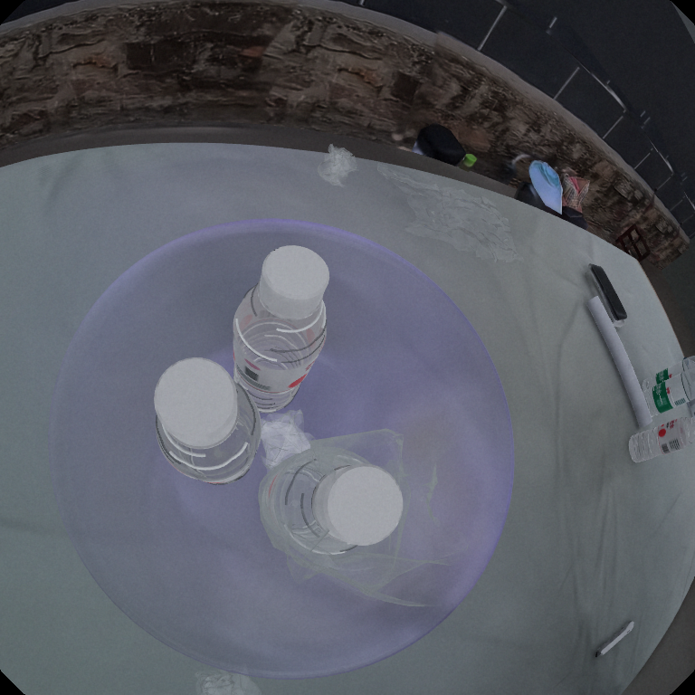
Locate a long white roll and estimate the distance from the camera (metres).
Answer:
(605, 321), 0.543 metres

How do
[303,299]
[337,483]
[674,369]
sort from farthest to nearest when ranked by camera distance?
[674,369] → [303,299] → [337,483]

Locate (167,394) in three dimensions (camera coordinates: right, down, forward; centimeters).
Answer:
(-6.7, 1.8, 10.9)

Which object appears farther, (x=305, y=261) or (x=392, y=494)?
(x=305, y=261)

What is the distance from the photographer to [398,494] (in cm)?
12.1

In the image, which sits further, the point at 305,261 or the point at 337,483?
the point at 305,261

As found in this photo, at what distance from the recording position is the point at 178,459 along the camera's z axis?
0.133 meters

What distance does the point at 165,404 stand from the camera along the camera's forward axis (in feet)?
0.352

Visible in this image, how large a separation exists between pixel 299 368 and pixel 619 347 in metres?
0.685

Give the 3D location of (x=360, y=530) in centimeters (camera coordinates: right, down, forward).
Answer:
(0.5, 6.9, 11.0)

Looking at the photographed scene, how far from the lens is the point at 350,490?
0.380 ft

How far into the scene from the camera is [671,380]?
1.466 ft

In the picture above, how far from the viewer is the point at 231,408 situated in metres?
0.115

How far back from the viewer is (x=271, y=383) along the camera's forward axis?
20.9cm

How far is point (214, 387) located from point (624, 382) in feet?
2.481

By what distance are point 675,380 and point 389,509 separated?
739 mm

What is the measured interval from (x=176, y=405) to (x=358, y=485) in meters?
0.075

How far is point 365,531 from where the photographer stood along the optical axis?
11.0cm
